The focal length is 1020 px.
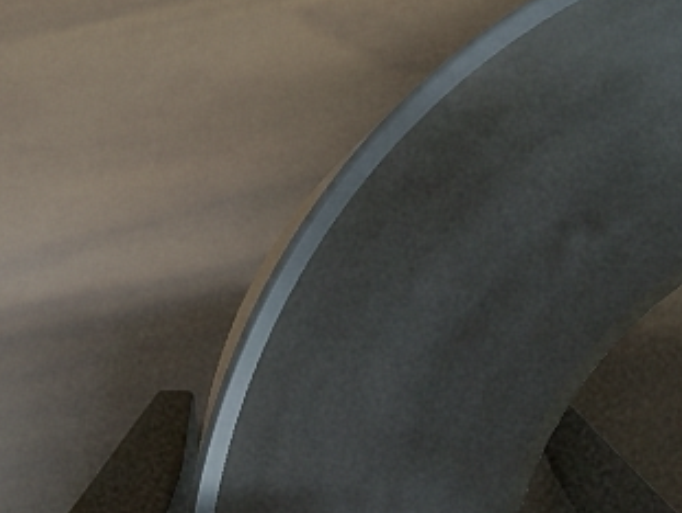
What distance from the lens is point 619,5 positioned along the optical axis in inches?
3.81

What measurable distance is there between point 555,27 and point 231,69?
0.271 feet

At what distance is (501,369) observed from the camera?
0.10 m

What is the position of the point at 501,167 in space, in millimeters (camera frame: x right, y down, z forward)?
(15, -8, 96)

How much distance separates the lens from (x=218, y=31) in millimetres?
169

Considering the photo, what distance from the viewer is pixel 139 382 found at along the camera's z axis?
0.541 feet

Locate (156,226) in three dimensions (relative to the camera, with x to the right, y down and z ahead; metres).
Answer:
(-0.030, -0.005, 0.167)

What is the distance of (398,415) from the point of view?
0.10m

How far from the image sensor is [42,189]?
166 mm

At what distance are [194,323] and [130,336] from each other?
0.035 ft

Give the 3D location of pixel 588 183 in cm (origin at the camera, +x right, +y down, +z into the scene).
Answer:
(2.3, -0.7, 9.6)

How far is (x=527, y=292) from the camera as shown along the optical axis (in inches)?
3.76

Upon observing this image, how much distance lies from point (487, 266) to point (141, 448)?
1.55 inches

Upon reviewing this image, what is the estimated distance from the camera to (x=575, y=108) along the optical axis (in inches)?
3.79

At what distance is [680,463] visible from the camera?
6.64 inches

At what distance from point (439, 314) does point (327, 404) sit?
0.01 m
